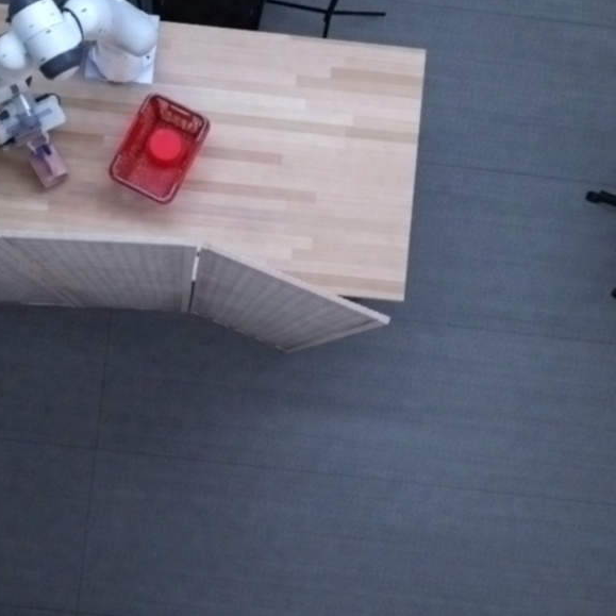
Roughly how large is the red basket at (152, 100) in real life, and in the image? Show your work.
Real span ≈ 28.4 cm
Opposite edges: (136, 192), (182, 104)
Span in the image = √((182 - 136)² + (192 - 104)²) = 99 px
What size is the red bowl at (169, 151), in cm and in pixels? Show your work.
Real span ≈ 11.6 cm
Opposite edges: (165, 127), (165, 168)
Span in the image = 168 - 127 = 41 px
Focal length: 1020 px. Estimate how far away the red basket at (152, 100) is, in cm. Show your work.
Distance = focal length · real span / span in the image = 1020 · 28.4 / 99 = 292.6 cm
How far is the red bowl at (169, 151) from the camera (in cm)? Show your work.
Distance = focal length · real span / span in the image = 1020 · 11.6 / 41 = 288.6 cm
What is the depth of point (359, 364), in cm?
381.0
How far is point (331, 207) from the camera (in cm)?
304.1
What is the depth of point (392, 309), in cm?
382.2
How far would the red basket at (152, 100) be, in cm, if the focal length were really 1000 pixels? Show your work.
Distance = focal length · real span / span in the image = 1000 · 28.4 / 99 = 286.9 cm
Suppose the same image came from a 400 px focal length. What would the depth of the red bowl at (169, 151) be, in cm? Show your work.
Distance = focal length · real span / span in the image = 400 · 11.6 / 41 = 113.2 cm
